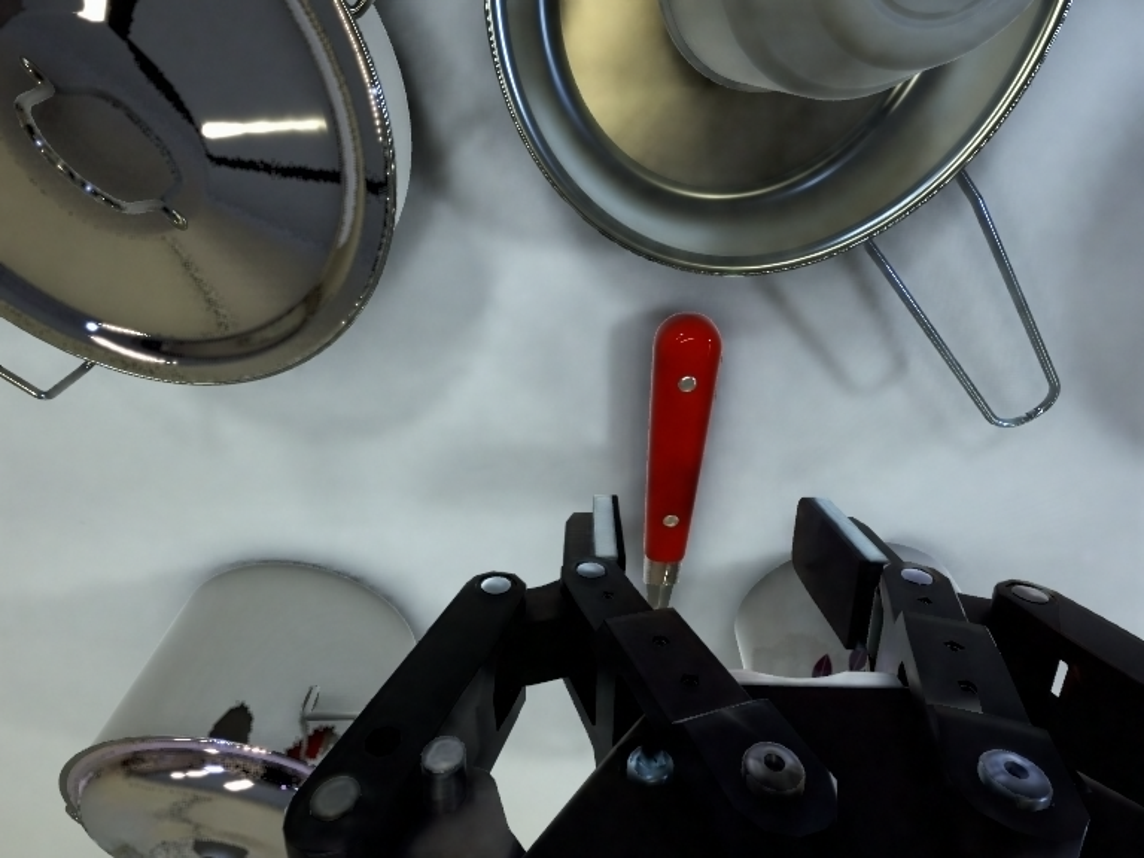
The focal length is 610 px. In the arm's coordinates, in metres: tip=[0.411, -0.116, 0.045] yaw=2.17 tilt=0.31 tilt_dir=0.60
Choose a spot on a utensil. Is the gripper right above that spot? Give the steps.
Utensil: pixel (672, 459)
Spot straight below the gripper: (693, 482)
Gap right in the picture ~ -0.007 m
Gap up in the picture ~ 0.010 m
Picture right, in the arm's axes = (cos(yaw), sin(yaw)) = (cos(2.17), sin(2.17)) = (-0.564, 0.826)
Picture up, in the arm's axes = (-sin(yaw), cos(yaw)) = (-0.826, -0.564)
Move = gap right * picture right + gap up * picture up = -0.007 * (-0.564, 0.826) + 0.010 * (-0.826, -0.564) = (-0.004, -0.011) m
New position = tip + move = (0.411, -0.116) + (-0.004, -0.011) = (0.407, -0.127) m
Distance to move = sqrt((-0.004)**2 + (-0.011)**2) = 0.012 m
Lined up (within 0.02 m)? 0.012 < 0.02, so yes
